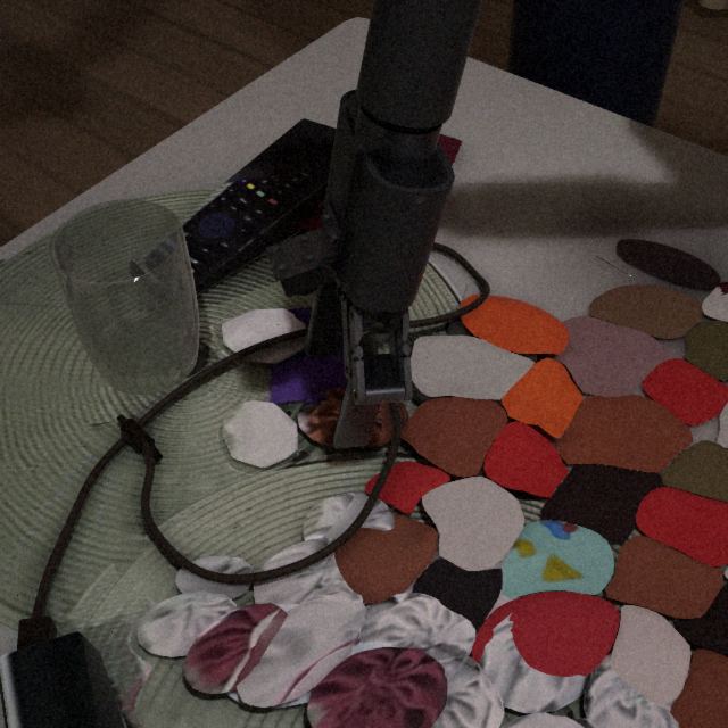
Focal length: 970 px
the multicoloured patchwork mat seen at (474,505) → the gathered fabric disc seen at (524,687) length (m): 0.113
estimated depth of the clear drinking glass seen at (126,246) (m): 0.657
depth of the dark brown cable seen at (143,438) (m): 0.620
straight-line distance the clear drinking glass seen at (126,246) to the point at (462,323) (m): 0.239
